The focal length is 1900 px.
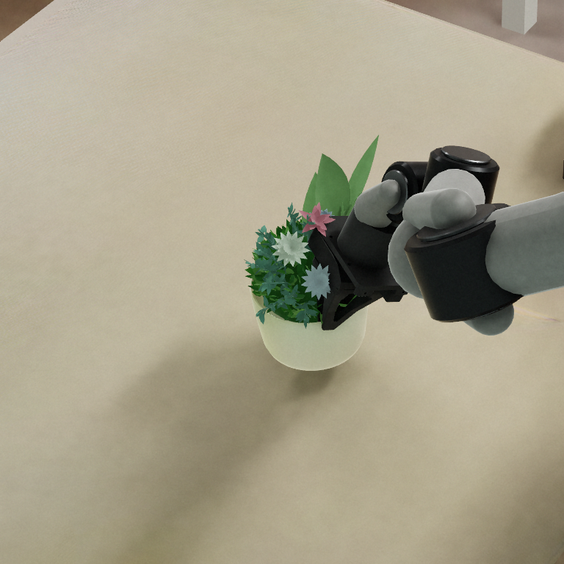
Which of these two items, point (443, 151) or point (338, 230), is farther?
point (338, 230)

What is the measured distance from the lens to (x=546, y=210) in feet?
4.526

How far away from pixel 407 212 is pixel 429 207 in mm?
65

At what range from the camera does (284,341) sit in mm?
1920

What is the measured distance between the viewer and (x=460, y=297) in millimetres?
1408

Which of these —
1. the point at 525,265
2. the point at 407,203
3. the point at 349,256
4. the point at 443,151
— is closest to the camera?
the point at 525,265

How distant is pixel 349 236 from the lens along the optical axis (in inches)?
71.35

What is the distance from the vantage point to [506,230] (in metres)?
1.392

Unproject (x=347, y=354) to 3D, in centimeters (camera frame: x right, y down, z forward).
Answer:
(6.7, 7.4, 194.6)

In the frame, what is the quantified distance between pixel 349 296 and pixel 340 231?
75mm

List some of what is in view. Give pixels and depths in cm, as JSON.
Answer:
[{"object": "potted plant", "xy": [297, 280], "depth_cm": 188.4}]

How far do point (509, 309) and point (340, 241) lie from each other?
40.9 cm

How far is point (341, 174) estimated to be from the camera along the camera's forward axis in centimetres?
187.2

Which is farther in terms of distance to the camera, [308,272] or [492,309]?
[308,272]

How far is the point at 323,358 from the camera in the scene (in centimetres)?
193.2

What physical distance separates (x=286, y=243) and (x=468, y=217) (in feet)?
1.422

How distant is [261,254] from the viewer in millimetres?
1850

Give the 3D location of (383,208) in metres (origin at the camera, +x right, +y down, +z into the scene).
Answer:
(0.094, -0.068, 1.757)
